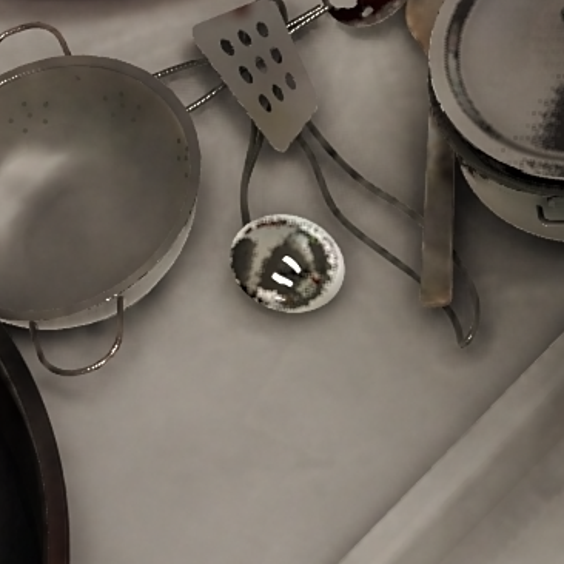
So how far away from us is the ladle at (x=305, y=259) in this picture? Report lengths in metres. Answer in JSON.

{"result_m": 1.062}

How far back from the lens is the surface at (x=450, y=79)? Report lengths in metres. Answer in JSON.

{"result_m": 1.051}

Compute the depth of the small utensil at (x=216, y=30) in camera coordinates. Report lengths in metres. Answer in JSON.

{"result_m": 1.120}

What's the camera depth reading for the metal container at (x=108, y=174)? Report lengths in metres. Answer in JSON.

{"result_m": 1.100}

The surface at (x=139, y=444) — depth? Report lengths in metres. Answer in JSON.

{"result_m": 1.059}

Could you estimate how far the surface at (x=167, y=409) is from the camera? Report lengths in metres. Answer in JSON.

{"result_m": 1.063}

